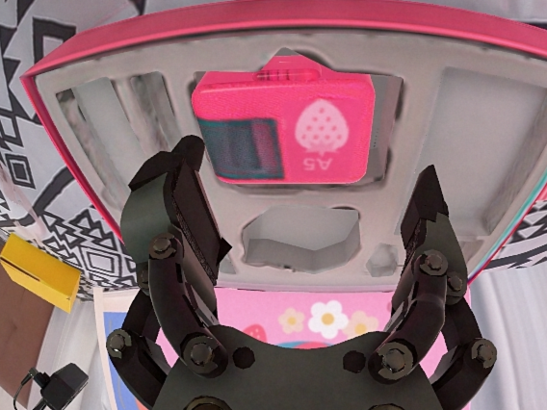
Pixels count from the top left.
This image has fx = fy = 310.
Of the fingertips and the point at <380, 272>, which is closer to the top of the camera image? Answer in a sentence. The fingertips are nearer the top of the camera image than the point at <380, 272>.
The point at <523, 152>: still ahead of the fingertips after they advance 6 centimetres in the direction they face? no
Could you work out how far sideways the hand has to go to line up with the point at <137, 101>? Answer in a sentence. Seen from the wrist camera, the point at <137, 101> is offset from the fingertips by 8.8 centimetres to the left.
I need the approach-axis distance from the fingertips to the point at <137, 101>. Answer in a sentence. Along the tool axis, the point at <137, 101> sits beyond the tool tip by 2.2 centimetres.
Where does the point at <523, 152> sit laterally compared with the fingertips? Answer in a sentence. The left-right offset of the point at <523, 152> with respect to the end effector is 13.7 centimetres to the right.
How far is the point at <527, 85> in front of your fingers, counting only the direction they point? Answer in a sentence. Counting only the direction the gripper points, the point at <527, 85> is ahead of the jaw tips by 3.9 centimetres.
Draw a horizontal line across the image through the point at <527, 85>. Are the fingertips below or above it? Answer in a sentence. The fingertips appear below the point at <527, 85> in the image.
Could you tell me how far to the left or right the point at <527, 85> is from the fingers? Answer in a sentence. With respect to the gripper tips, the lateral displacement of the point at <527, 85> is 11.9 centimetres to the right.
